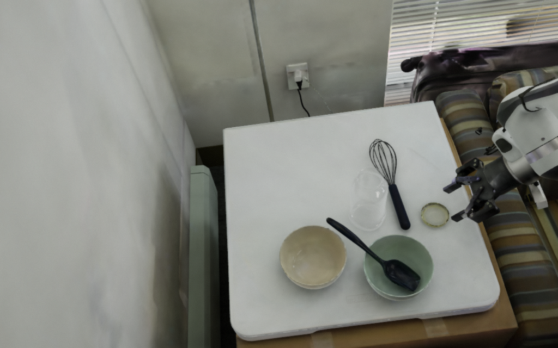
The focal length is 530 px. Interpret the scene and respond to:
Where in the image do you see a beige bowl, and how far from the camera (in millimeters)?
(313, 265), 1237 millimeters

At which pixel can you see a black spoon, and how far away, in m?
(410,283), 1.172 m

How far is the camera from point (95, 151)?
109.0cm

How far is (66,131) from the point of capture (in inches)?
37.83

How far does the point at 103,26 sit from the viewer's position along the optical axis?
123.9 centimetres

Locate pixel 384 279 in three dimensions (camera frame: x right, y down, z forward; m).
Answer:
(0.238, 0.239, 1.199)

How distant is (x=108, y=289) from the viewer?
106.1 cm

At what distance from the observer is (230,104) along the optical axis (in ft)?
6.590

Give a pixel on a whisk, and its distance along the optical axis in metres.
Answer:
[396, 196], 1.294 metres

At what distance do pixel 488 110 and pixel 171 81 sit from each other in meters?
1.068

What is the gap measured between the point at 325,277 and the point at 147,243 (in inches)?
18.52

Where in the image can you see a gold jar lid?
(435, 215)

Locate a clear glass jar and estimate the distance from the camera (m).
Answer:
[369, 198], 1.165 m

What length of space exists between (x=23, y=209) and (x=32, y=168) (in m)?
0.074

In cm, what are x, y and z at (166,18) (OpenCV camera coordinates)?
(-35.4, -49.1, 167.3)

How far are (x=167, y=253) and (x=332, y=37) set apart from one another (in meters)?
0.890

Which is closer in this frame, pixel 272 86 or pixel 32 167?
pixel 32 167

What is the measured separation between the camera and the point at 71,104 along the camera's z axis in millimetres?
998

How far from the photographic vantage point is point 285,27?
174.1cm

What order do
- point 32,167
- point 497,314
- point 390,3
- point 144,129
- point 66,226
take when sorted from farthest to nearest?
1. point 390,3
2. point 144,129
3. point 497,314
4. point 66,226
5. point 32,167

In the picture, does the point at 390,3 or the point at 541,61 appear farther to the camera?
the point at 541,61

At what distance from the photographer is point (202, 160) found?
2267 millimetres
